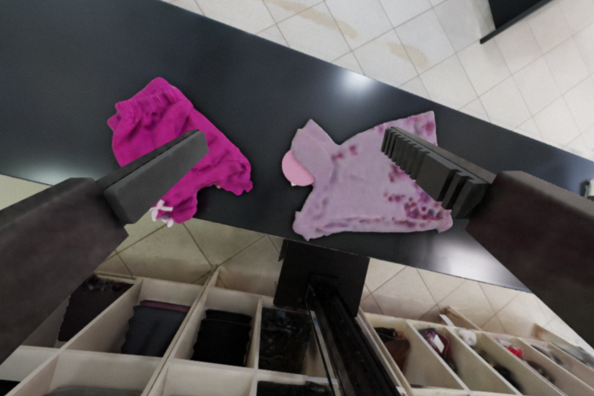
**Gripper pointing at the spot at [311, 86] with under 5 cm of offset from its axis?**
yes

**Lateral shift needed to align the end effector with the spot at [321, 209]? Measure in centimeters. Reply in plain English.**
Just about 4.6 cm right.

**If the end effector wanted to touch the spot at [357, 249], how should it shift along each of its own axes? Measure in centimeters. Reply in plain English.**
You'd move 11.8 cm right, 25.8 cm down and 13.9 cm forward.

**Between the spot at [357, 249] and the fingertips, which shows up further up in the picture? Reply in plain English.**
The fingertips are further up in the picture.

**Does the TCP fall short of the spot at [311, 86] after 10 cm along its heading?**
yes

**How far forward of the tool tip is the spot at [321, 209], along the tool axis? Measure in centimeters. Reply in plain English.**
Around 15.5 cm forward.

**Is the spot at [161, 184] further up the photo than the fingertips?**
No.

